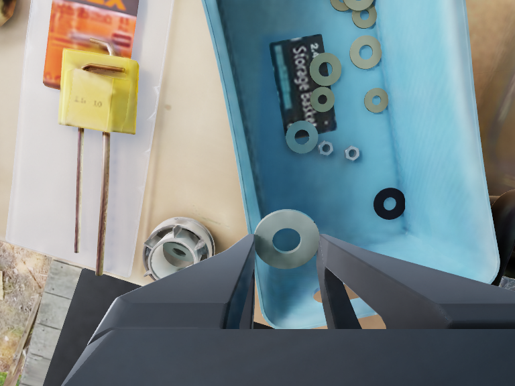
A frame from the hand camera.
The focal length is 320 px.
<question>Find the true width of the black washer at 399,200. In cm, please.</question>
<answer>2.4 centimeters</answer>
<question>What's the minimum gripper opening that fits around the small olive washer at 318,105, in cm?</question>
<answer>1.8 centimeters</answer>
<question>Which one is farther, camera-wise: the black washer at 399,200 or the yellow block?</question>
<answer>The black washer</answer>
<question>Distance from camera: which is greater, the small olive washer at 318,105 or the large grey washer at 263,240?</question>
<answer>The small olive washer</answer>
